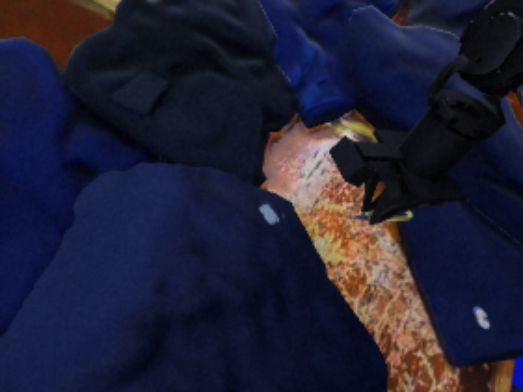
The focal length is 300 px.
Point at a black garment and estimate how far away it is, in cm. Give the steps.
Position in the image: (218, 71)
Edge pixels: (119, 2), (278, 129)
Size in the image = sqrt((278 - 119)^2 + (129 - 2)^2) = 203 px
True size ≈ 35.1 cm
Depth = focal length * true size / size in the image = 300 * 35.1 / 203 = 51.9 cm
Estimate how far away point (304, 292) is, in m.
0.374
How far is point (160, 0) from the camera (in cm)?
55.6
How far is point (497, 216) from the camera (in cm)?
52.5
